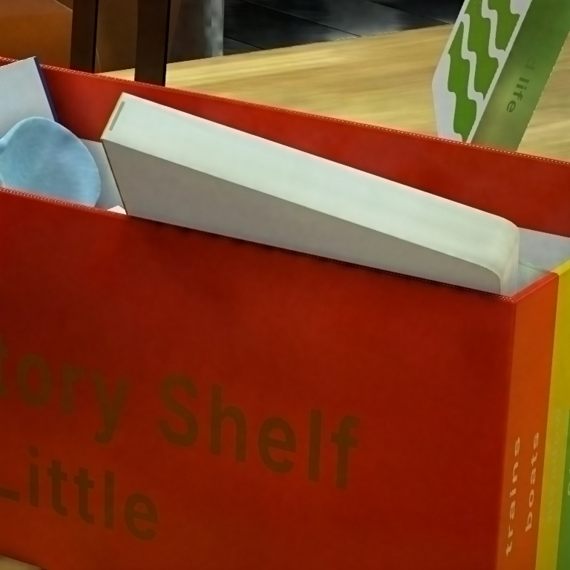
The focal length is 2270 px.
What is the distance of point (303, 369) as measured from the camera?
19.66 inches

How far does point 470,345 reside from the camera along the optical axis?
1.562ft

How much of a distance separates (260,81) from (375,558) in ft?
1.818

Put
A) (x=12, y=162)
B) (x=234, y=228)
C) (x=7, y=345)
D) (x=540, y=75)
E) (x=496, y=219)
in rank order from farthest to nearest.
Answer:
(x=540, y=75), (x=12, y=162), (x=7, y=345), (x=234, y=228), (x=496, y=219)

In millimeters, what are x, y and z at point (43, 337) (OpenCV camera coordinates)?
(-57, 12, 535)

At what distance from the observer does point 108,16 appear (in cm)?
250.1

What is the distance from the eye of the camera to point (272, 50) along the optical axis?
109.5 cm

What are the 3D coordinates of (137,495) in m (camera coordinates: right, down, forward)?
(-0.034, 0.049, 0.533)

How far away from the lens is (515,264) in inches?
18.88

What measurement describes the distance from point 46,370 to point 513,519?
0.119 meters

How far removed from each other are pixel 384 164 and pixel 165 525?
0.122 metres

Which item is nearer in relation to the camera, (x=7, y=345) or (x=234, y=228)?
(x=234, y=228)

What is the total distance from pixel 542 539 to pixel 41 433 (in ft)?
0.402

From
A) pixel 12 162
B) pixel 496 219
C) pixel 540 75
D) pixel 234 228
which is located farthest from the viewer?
pixel 540 75

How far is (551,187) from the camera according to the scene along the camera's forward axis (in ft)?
1.880

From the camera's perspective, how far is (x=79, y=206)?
519 mm

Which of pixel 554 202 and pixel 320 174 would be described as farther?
pixel 554 202

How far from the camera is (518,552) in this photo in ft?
1.633

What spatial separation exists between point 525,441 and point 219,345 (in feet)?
0.237

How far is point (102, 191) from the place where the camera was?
0.646 metres

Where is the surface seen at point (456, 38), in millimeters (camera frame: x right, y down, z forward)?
(59, -85, 787)

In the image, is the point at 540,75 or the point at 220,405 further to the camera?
the point at 540,75

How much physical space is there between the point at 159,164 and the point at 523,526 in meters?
0.112
